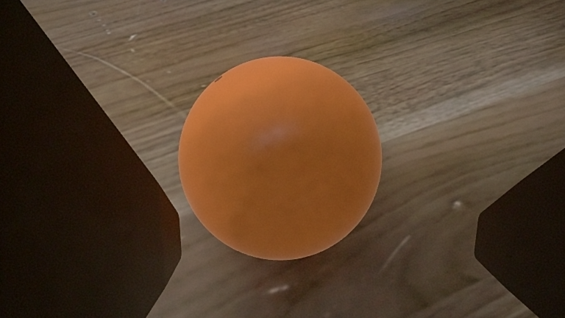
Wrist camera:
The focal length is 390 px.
Prompt: Could you tell me the width of the orange ball (centimeters)? Reply in plain English.
Response: The breadth of the orange ball is about 6.7cm.

Prompt: The orange ball — depth (centimeters)? Reply in plain English.
Response: The estimated depth of the orange ball from the camera is 11.1cm.

